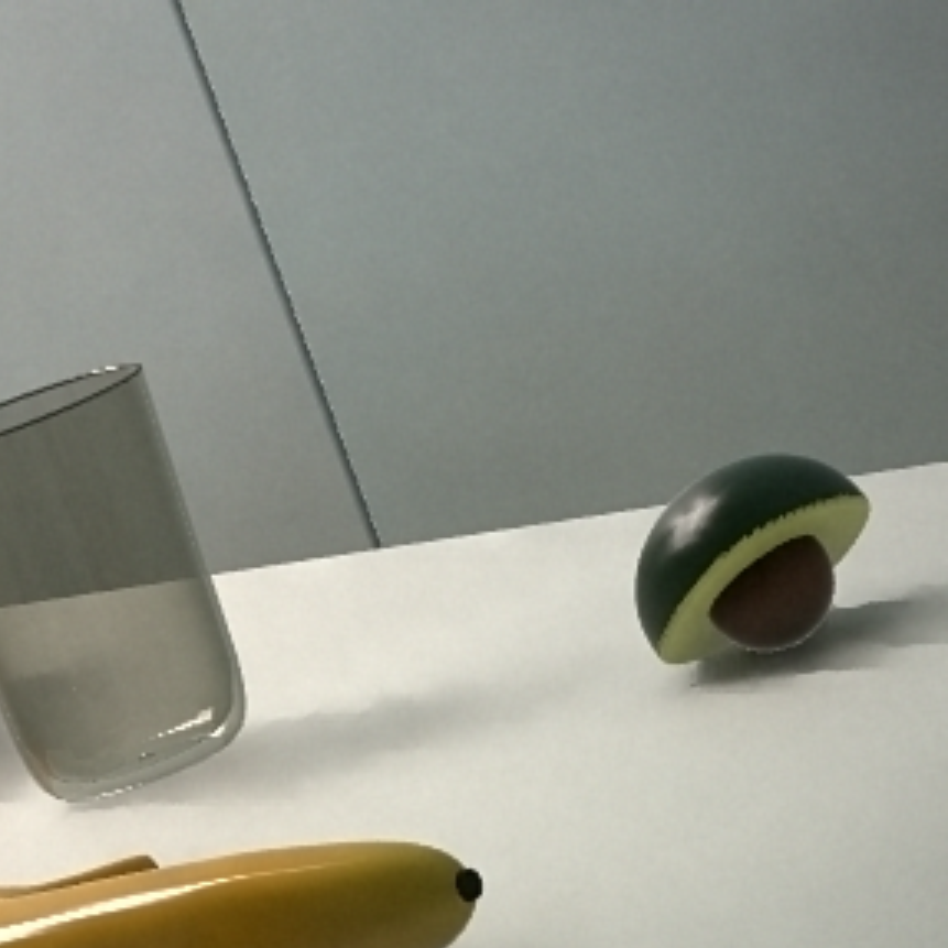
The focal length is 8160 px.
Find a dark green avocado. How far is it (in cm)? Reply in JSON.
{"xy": [754, 573], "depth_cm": 189.5}
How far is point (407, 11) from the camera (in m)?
2.412
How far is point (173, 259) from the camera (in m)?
2.525
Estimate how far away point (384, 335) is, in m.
2.474
